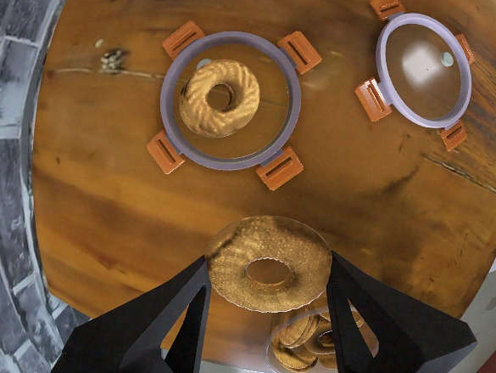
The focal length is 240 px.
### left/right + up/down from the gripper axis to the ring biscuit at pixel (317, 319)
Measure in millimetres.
44 millimetres right / 107 millimetres down.

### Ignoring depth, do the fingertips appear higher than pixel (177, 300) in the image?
Yes.

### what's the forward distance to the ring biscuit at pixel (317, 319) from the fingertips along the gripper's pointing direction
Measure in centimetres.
3.7 centimetres.

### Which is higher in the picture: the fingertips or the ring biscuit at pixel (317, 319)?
The fingertips.

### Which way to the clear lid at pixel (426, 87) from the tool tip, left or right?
Right.

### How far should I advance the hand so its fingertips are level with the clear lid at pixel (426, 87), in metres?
0.119 metres.

